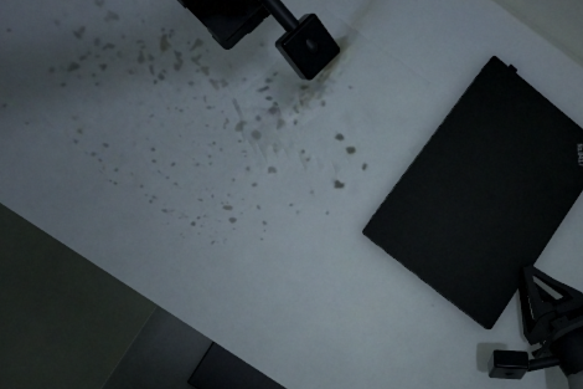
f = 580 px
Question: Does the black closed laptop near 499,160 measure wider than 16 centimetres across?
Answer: Yes

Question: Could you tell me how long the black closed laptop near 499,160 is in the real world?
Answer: 31.1 centimetres

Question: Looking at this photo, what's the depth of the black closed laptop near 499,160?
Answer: 77.7 centimetres

